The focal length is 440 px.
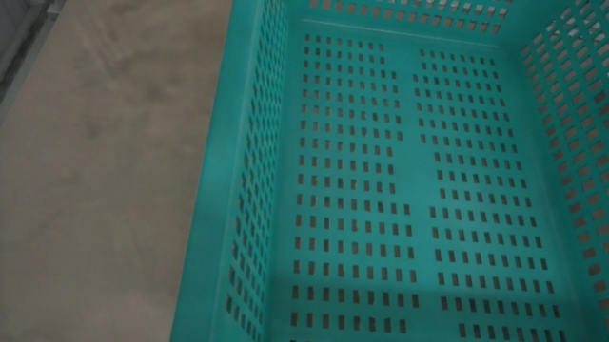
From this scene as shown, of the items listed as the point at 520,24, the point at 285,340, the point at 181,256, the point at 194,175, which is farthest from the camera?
the point at 520,24

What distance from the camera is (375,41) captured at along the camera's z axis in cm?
37.6

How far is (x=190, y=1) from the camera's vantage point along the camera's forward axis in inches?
14.79

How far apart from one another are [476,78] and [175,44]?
0.815ft

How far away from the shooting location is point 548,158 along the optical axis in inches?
12.67

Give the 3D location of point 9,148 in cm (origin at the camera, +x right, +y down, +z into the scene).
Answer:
(-19.0, -1.4, 28.2)

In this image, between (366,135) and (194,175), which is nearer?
(194,175)

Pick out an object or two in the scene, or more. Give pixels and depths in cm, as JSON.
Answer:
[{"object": "teal plastic basket", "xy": [283, 29], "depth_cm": 32.8}]

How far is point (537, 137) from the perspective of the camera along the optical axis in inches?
13.24

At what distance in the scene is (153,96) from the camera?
319 mm

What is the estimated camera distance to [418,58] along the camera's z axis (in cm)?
37.3

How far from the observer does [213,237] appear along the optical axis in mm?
157

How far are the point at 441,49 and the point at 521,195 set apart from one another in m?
0.145

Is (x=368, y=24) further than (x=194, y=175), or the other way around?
(x=368, y=24)

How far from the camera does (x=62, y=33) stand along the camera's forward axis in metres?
0.338

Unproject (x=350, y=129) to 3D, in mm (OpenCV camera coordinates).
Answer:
(34, -31, 328)

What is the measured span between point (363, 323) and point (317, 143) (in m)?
0.128

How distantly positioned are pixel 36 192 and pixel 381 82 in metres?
0.255
